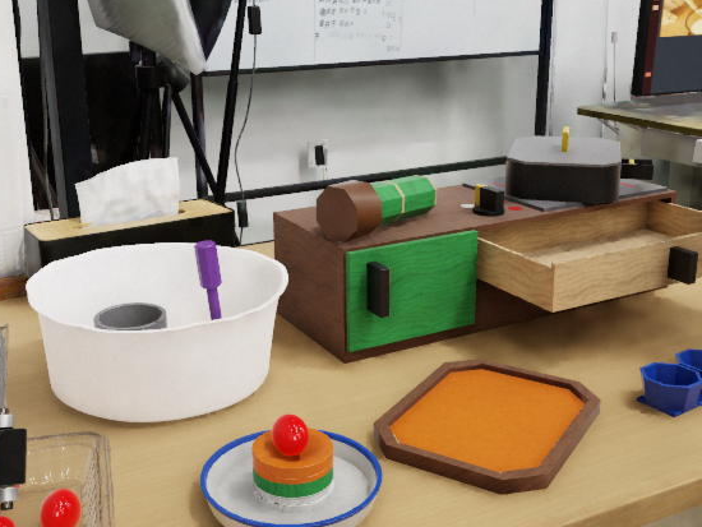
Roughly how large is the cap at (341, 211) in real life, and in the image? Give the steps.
Actual size ≈ 6.0 cm
Opposite edges: (316, 211), (381, 211)
Size in pixels = 381 - 316 = 65 px
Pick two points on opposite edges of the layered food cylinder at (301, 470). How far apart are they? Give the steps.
Actual size ≈ 5.4 cm
Opposite edges: (252, 472), (332, 469)
Size in pixels = √((332 - 252)² + (472 - 469)²) = 80 px
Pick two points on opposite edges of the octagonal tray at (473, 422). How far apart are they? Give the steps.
Actual size ≈ 14.2 cm
Opposite edges: (394, 404), (576, 446)
Size in pixels = √((576 - 394)² + (446 - 404)²) = 187 px
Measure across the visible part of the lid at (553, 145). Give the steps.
Actual size ≈ 11.5 cm
Opposite edges: (513, 144), (620, 148)
Size in pixels = √((620 - 513)² + (148 - 144)²) = 107 px
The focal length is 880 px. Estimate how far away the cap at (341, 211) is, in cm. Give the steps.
Distance from the camera = focal length · actual size / size in pixels = 880 · 6.0 / 65 = 81.2 cm
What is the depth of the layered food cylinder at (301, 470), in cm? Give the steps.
Distance from the camera = focal length · actual size / size in pixels = 880 · 5.4 / 80 = 59.4 cm
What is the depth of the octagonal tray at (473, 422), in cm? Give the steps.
Distance from the camera = focal length · actual size / size in pixels = 880 · 14.2 / 187 = 66.8 cm
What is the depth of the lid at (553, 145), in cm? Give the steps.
Distance from the camera = focal length · actual size / size in pixels = 880 · 11.5 / 107 = 94.6 cm
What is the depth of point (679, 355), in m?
0.76
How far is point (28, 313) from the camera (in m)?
0.96
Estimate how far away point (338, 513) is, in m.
0.59
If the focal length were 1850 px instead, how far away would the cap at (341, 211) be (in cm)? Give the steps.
Distance from the camera = focal length · actual size / size in pixels = 1850 · 6.0 / 65 = 170.8 cm
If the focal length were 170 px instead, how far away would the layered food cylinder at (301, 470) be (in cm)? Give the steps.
Distance from the camera = focal length · actual size / size in pixels = 170 · 5.4 / 80 = 11.5 cm
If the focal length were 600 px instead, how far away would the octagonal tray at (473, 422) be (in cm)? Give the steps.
Distance from the camera = focal length · actual size / size in pixels = 600 · 14.2 / 187 = 45.6 cm
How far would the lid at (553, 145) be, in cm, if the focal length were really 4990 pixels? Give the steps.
Distance from the camera = focal length · actual size / size in pixels = 4990 · 11.5 / 107 = 536.3 cm
